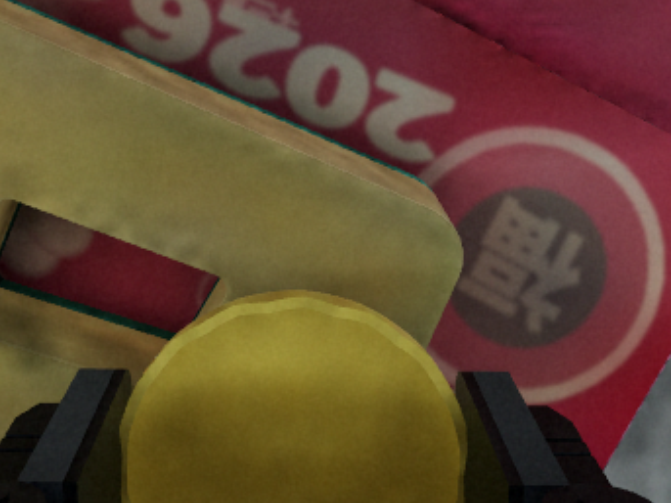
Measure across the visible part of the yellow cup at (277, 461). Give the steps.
Actual size ~ 4.7 cm
Edge pixels: (121, 461), (465, 461)
Apparent size = 465 - 121 = 344 px
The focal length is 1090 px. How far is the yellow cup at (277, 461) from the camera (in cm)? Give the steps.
Distance = focal length * actual size / apparent size = 1090 * 4.7 / 344 = 14.9 cm
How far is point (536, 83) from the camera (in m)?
0.191
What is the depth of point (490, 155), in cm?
19.4
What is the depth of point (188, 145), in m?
0.165
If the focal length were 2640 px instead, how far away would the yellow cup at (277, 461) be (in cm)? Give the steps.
Distance = focal length * actual size / apparent size = 2640 * 4.7 / 344 = 36.1 cm
